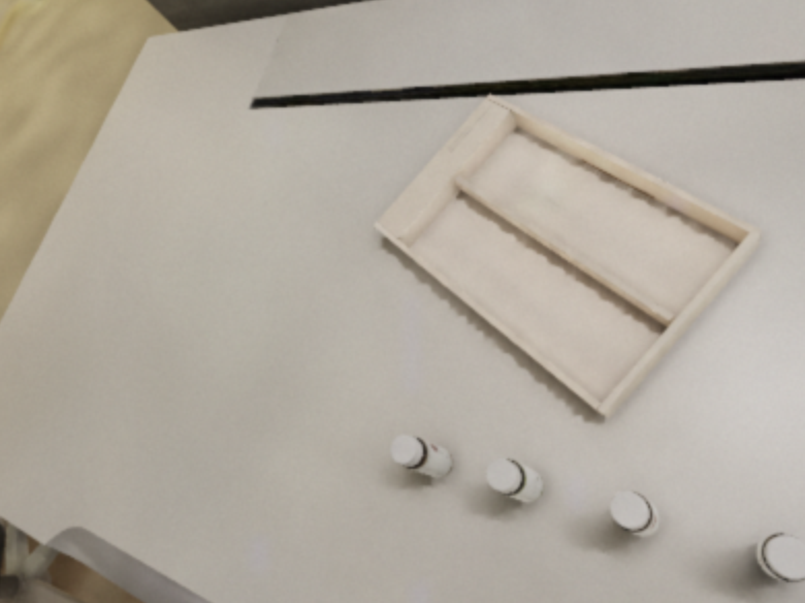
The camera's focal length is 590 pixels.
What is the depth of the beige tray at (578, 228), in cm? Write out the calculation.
Real size ≈ 18.2 cm
Edge pixels: (493, 323), (627, 162)
Apparent size = √((627 − 493)² + (323 − 162)²) = 209 px
Depth = focal length × real size / apparent size = 590 × 18.2 / 209 = 51.4 cm
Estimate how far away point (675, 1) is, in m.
0.592
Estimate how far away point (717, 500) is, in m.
0.407
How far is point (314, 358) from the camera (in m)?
0.612
